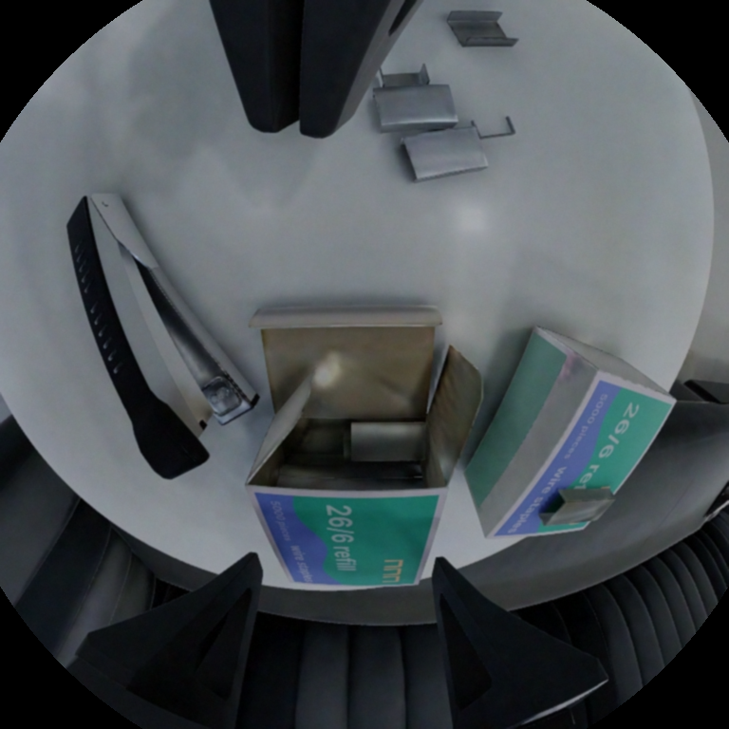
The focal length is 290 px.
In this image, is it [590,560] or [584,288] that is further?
[590,560]

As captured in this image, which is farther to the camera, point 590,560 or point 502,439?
point 590,560

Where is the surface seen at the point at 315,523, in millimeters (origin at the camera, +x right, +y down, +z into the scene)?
(-14, 45, 75)

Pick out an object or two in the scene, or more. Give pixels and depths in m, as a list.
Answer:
- silver staple strip [439, 155]: 0.059 m
- black stapler [173, 403]: 0.062 m
- closed staple box [566, 431]: 0.062 m
- open staple box [334, 348]: 0.087 m

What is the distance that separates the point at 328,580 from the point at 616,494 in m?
0.424

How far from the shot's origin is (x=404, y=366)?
0.090 meters

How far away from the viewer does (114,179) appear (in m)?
0.061

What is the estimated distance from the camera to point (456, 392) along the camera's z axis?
7.8 centimetres

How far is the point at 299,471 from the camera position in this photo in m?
0.096

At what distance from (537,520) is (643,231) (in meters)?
0.114

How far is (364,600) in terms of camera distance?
14.18 inches

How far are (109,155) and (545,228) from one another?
5.90 inches

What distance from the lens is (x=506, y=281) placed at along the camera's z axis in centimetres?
7.9

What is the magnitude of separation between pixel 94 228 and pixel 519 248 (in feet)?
0.409

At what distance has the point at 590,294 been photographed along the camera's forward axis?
0.079 meters

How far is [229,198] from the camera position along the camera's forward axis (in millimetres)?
69

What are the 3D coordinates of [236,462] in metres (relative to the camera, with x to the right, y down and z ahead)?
(-0.053, 0.041, 0.110)

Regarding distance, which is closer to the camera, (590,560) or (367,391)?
(367,391)
